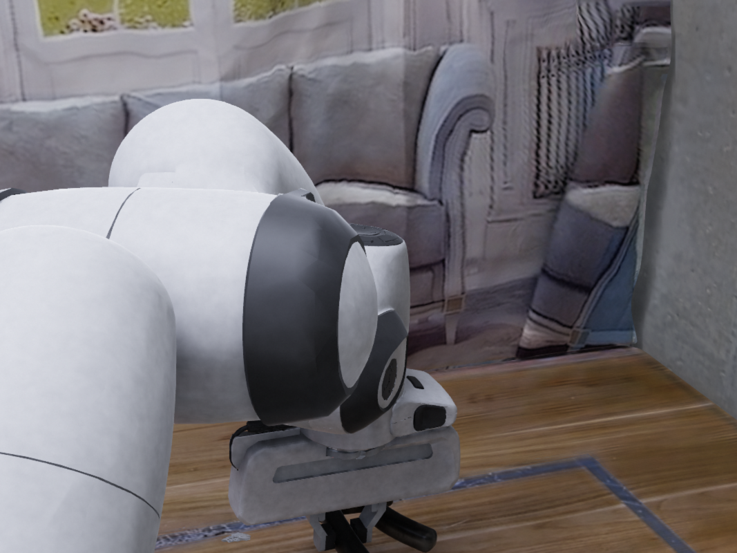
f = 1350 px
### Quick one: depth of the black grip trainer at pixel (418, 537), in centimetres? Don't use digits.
One hundred seventeen centimetres

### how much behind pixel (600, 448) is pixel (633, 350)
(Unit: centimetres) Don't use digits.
Twenty-five centimetres

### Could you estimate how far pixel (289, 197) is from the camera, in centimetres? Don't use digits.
Sixty-two centimetres

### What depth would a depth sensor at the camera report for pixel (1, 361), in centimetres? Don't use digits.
Forty-seven centimetres

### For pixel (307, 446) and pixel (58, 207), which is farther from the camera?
Pixel (307, 446)

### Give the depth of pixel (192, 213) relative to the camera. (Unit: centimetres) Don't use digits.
Fifty-nine centimetres

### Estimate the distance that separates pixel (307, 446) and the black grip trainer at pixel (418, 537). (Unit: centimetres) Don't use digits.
Fifteen centimetres

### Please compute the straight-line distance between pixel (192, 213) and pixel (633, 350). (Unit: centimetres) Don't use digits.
One hundred twenty-seven centimetres

